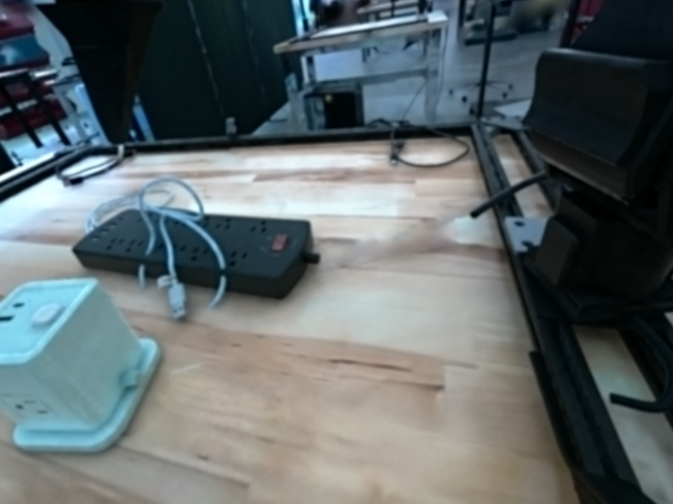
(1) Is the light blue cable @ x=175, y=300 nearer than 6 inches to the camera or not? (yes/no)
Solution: no
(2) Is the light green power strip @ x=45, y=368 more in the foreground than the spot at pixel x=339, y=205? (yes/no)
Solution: yes
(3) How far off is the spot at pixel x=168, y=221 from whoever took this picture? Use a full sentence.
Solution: The estimated depth of the spot at pixel x=168, y=221 from the camera is 14.9 inches.
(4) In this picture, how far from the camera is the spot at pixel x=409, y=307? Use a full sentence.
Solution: The spot at pixel x=409, y=307 is at a depth of 11.3 inches.
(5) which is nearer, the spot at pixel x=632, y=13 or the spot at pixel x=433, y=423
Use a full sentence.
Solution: Looking at the spot at pixel x=632, y=13 and the spot at pixel x=433, y=423, what sits nearer the lens is the spot at pixel x=632, y=13.
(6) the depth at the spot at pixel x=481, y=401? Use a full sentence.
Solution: The range from the camera to the spot at pixel x=481, y=401 is 8.9 inches.
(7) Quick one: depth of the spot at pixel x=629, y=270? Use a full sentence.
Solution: The estimated depth of the spot at pixel x=629, y=270 from the camera is 8.4 inches.
